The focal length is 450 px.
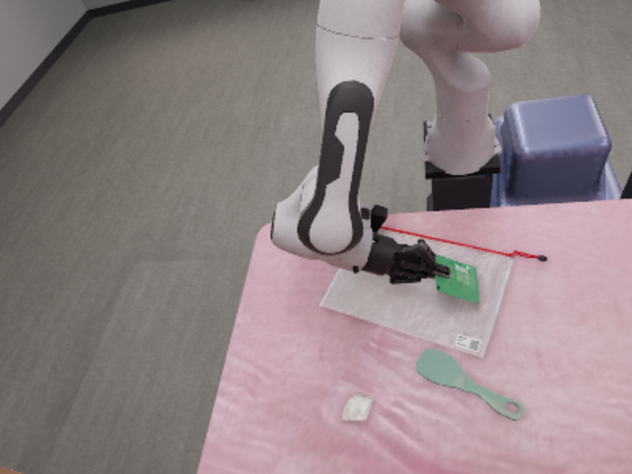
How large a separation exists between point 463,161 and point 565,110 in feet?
0.98

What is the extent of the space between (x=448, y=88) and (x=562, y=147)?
1.087 feet

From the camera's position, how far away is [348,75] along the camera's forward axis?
584 mm

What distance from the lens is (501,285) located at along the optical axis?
0.88 meters

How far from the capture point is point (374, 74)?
59.1 cm

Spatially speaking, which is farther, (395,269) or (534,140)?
(534,140)

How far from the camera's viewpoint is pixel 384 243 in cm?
80.4

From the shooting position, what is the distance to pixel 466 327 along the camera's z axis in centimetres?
84.8

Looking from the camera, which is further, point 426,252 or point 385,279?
point 385,279

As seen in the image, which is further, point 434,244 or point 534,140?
point 534,140

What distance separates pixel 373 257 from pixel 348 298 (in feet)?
0.60

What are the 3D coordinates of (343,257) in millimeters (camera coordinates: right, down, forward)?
(48, 37, 785)

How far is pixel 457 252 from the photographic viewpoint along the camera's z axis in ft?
3.14

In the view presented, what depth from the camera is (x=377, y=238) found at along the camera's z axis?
2.647ft

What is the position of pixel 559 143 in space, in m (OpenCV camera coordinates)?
(0.560, -0.215, 1.061)

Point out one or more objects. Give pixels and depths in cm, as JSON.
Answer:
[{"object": "green utensil", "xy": [438, 363], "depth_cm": 81.3}, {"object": "green flat packet", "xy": [459, 283], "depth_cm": 85.1}, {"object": "small white packet", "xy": [357, 402], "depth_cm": 79.5}]

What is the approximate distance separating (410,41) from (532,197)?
539mm

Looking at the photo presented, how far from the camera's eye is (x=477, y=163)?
1.07m
